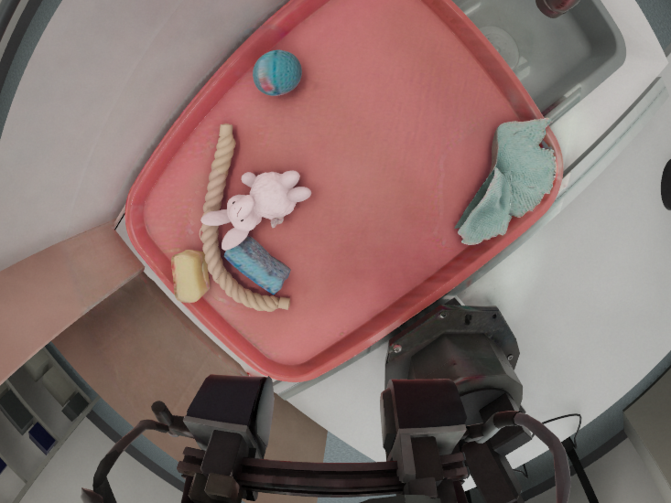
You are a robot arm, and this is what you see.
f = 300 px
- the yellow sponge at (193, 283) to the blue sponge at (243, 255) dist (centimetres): 6.5
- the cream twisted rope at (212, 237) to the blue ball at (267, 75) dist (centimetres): 16.1
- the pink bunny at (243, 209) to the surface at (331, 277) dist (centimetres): 11.2
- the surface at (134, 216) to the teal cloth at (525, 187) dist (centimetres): 41.3
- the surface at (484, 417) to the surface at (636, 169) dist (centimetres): 36.1
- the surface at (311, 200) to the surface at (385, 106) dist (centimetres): 11.0
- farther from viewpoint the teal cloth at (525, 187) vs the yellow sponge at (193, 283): yellow sponge
